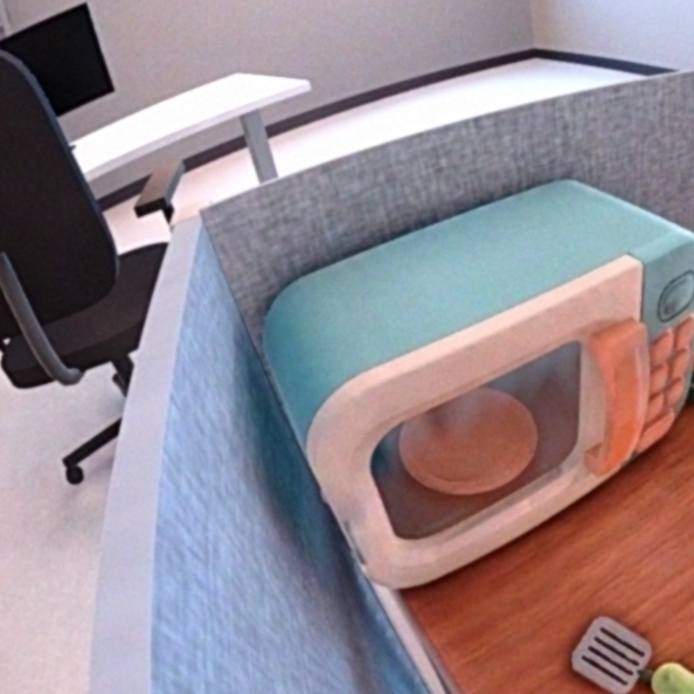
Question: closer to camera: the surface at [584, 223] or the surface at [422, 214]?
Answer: surface at [584, 223]

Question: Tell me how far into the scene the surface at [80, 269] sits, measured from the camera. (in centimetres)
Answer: 99.6

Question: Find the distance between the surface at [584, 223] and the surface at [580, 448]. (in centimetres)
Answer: 12.4

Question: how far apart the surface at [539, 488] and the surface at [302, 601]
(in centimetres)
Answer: 14.4

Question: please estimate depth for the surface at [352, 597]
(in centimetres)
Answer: 36.3

